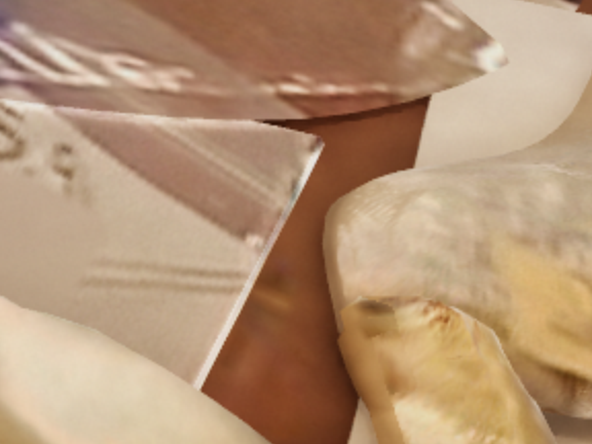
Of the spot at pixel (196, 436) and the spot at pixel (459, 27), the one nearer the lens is the spot at pixel (196, 436).
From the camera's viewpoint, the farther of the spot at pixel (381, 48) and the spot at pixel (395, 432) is the spot at pixel (381, 48).
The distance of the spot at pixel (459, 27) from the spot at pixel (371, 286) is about 5.8 cm.
